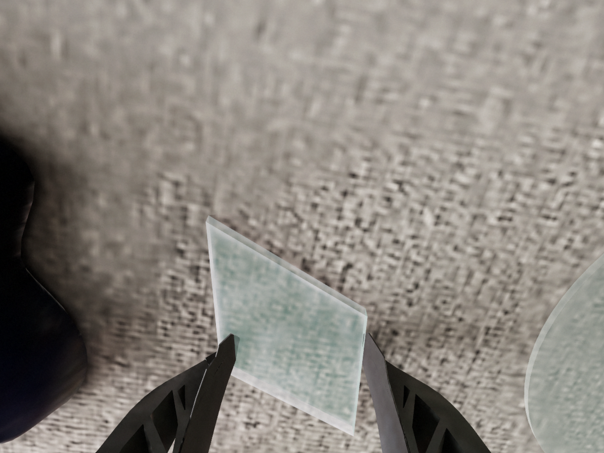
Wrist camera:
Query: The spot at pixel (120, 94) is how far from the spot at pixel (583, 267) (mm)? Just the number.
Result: 150
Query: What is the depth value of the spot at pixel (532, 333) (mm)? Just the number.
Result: 156
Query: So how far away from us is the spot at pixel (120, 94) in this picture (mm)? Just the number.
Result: 119
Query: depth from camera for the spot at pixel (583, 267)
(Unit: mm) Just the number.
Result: 144
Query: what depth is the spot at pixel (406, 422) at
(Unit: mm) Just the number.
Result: 112
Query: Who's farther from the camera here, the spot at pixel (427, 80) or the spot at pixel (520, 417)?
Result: spot at pixel (520, 417)
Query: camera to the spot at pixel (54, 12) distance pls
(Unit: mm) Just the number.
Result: 110
